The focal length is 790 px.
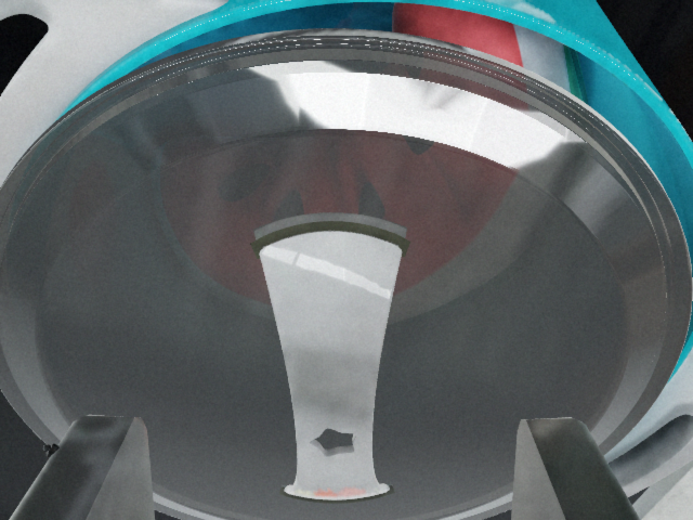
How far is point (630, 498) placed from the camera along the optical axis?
0.311 m

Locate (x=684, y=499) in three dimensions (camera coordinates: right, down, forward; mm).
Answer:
(137, 97, 321)

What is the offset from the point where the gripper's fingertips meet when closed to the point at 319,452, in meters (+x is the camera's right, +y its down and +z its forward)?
(-0.002, 0.004, 0.030)

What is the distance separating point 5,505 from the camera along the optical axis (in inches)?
12.36

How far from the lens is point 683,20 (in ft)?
0.591

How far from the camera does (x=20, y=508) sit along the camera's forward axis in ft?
0.222

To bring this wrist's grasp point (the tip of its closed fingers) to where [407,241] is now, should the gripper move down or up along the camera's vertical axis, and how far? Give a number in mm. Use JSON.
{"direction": "up", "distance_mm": 28}

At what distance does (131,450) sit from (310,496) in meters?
0.062

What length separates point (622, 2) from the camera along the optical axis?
177mm

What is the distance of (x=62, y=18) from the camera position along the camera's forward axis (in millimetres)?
95

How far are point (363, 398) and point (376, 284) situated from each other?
1.8 centimetres

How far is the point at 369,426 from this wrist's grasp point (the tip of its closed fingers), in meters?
0.027

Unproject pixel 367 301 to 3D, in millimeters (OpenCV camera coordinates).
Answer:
(3, 6, 106)

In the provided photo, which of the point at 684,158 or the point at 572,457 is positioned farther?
the point at 684,158

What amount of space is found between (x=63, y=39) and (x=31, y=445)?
227 mm

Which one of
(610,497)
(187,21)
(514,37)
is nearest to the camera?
(610,497)

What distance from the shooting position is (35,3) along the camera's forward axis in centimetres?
9.3

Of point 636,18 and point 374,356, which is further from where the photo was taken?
point 636,18

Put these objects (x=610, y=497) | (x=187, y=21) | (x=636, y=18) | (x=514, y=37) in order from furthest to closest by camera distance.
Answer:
(x=636, y=18)
(x=514, y=37)
(x=187, y=21)
(x=610, y=497)

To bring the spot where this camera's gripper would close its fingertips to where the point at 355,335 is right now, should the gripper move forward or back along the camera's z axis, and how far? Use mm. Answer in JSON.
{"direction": "forward", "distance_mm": 18}

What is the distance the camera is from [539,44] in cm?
13.2

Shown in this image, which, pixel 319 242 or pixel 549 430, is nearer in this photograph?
pixel 549 430

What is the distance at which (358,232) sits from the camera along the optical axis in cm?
10.4

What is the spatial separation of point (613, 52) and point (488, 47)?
37 mm

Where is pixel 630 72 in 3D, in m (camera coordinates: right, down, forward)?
(0.036, -0.024, 0.100)
